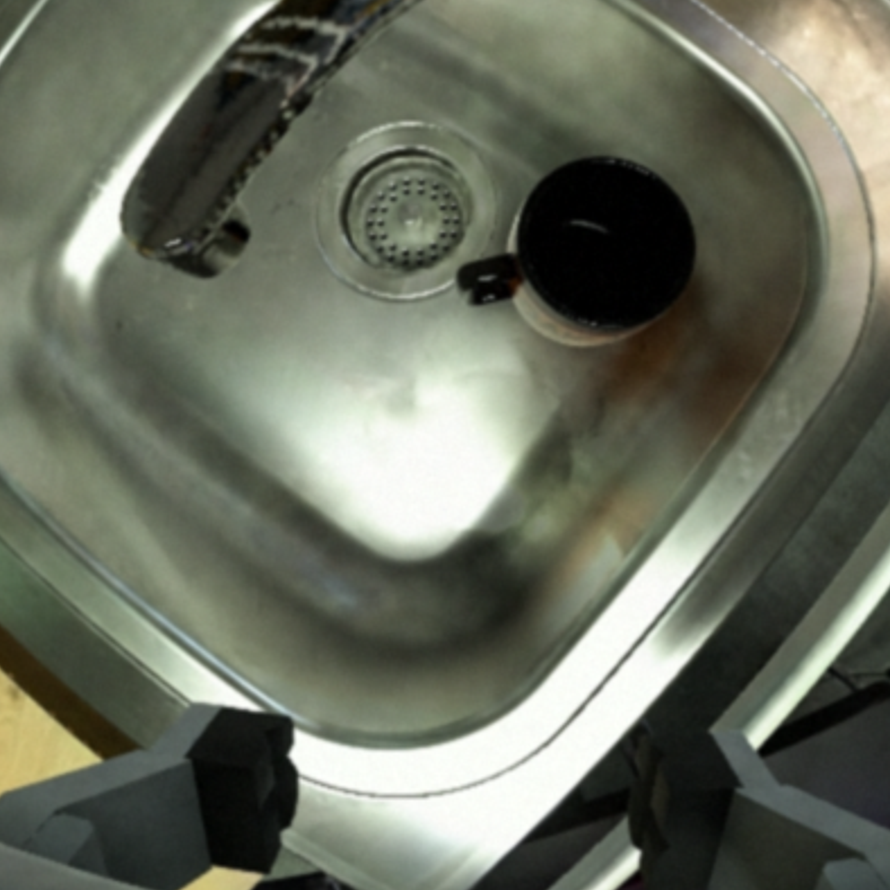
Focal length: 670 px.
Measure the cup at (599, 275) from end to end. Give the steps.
Real span ≈ 8.2 cm
Opposite edges: (523, 203), (650, 323)
Apparent span = √((650 − 523)² + (323 − 203)²) = 175 px
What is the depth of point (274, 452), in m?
0.412
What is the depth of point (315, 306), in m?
0.397
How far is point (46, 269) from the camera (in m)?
0.365
